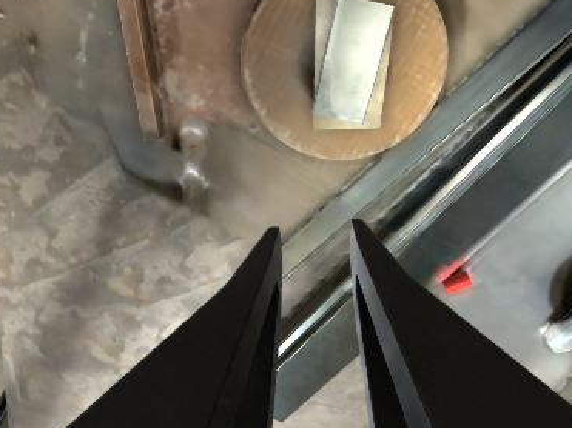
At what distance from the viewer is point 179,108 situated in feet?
0.985

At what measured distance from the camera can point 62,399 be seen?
47.6cm

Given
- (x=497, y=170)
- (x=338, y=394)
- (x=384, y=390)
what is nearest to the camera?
(x=384, y=390)

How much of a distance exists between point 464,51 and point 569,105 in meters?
0.075

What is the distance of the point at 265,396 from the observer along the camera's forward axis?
0.099m

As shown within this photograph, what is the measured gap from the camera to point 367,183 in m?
0.313

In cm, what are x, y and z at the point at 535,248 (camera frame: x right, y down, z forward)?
(21.4, 2.4, 34.4)

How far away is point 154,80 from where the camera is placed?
288mm

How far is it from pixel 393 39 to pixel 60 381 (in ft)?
1.530

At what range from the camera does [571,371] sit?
0.412 meters

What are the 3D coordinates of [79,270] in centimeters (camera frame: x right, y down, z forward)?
(-18.6, 4.4, 38.6)

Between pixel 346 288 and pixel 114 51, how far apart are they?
25.9cm

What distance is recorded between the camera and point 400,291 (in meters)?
0.074

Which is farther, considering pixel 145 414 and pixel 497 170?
pixel 497 170

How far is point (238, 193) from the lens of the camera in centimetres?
33.5

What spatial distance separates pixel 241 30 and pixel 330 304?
9.17 inches

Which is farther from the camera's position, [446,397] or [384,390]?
[384,390]
